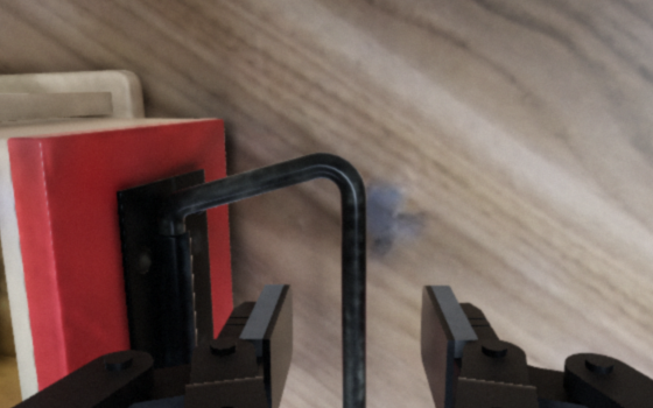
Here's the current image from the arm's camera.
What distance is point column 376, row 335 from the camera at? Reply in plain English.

0.223 metres, roughly.

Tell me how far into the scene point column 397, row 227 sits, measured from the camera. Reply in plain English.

It's 0.212 metres away.

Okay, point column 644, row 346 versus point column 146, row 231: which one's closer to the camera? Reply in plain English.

Point column 146, row 231, it seems.

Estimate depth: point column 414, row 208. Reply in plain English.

I'd say 0.208 metres.

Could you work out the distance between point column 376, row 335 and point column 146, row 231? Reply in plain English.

Best guess: 0.101 metres.

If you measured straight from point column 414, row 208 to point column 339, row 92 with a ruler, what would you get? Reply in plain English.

It comes to 0.050 metres.

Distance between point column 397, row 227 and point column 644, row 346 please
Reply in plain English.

I get 0.095 metres.

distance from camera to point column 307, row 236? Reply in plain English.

Estimated at 0.224 metres.

